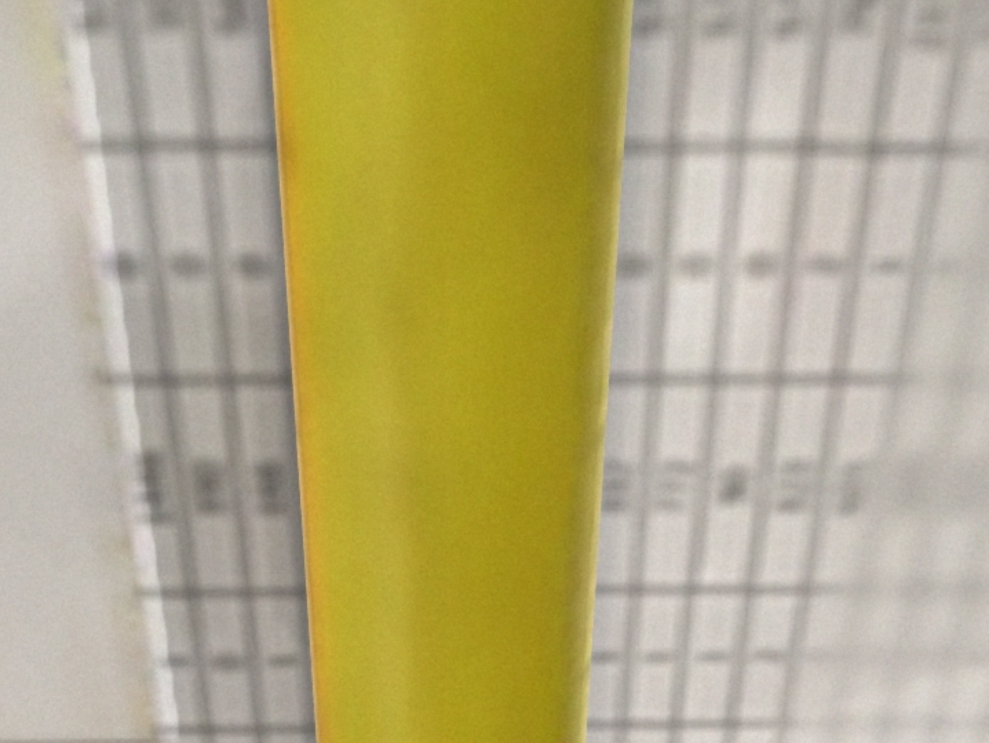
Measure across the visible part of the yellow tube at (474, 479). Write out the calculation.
Real size ≈ 1.7 cm
Edge pixels: (298, 479), (601, 479)
Apparent size = 601 − 298 = 303 px
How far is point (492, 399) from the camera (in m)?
0.07
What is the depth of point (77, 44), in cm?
7.7
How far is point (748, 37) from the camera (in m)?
0.08
